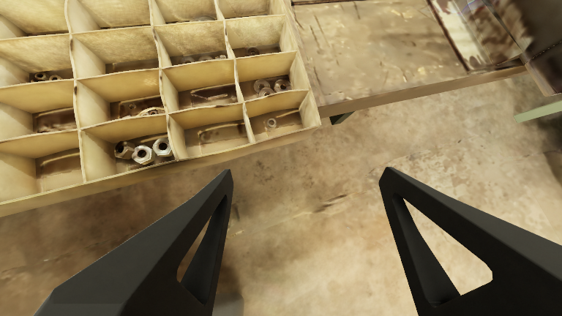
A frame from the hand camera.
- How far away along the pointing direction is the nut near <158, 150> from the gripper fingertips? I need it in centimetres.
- 6.0 cm from the fingertips.
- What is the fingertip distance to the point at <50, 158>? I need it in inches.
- 9.0 in from the fingertips.
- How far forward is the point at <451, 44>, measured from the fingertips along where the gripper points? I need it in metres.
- Still 0.242 m.
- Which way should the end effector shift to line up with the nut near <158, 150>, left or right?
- I'd say left.
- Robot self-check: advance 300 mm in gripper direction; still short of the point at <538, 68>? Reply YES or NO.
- NO.
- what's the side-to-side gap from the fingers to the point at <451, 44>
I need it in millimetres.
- Approximately 237 mm to the right.
